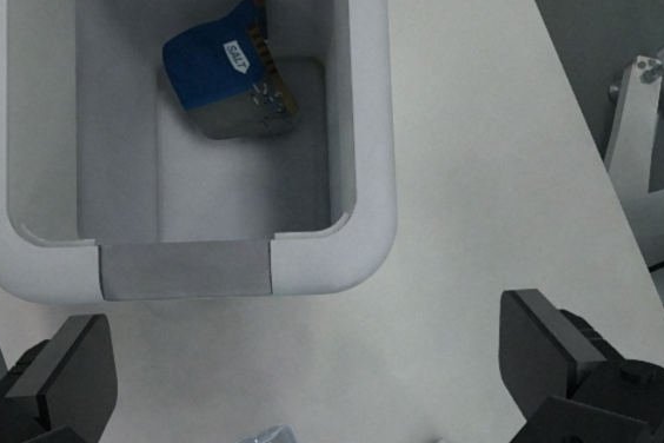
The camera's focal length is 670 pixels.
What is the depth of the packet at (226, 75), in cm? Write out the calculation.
Actual size: about 8.7 cm
Edge pixels: (175, 91), (274, 61)
Size in pixels = sqrt((274 - 175)^2 + (91 - 61)^2) = 103 px
Distance = focal length * actual size / size in pixels = 670 * 8.7 / 103 = 56.6 cm
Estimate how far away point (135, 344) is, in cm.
62.1
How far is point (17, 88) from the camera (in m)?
0.311
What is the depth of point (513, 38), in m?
0.655
